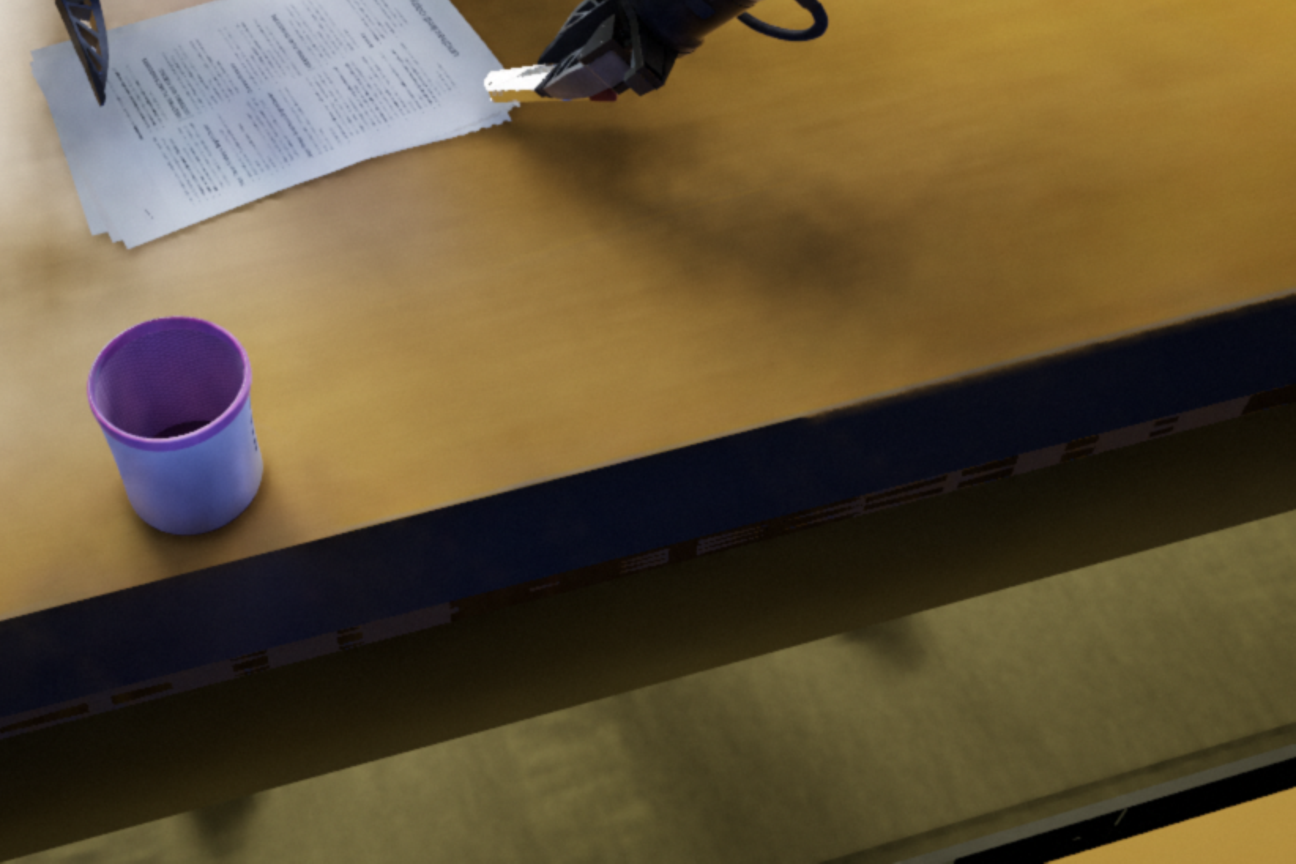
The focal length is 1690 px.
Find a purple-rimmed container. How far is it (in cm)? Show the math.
Pixel: (166, 398)
Opposite edges: (143, 321), (229, 523)
Size in pixels = sqrt((229 - 143)^2 + (523 - 321)^2) = 220 px
Actual size: about 12.6 cm
Distance from the camera = focal length * actual size / size in pixels = 1690 * 12.6 / 220 = 96.8 cm
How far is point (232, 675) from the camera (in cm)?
93.3
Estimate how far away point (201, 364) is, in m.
0.97
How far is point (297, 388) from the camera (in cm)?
103.4
